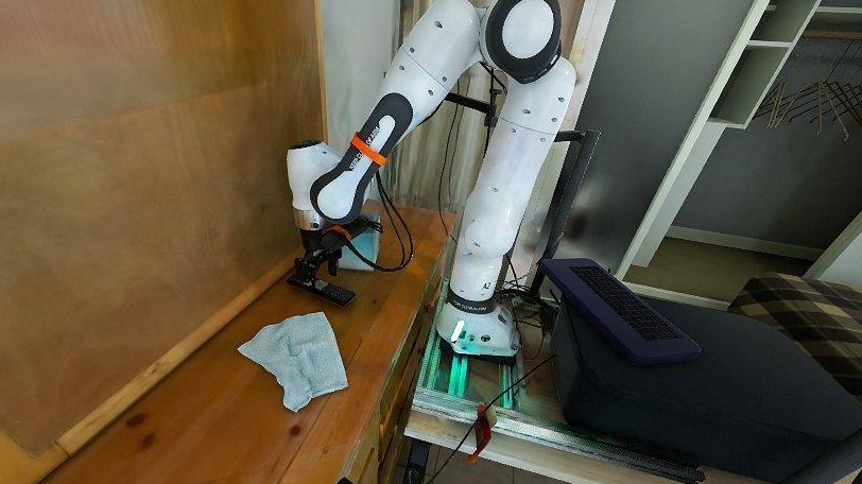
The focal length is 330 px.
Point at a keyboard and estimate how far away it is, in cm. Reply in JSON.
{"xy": [614, 317], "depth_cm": 73.9}
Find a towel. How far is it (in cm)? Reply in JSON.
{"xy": [285, 352], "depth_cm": 67.7}
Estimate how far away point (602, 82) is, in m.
1.51
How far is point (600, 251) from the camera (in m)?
1.90
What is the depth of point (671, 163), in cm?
158.2
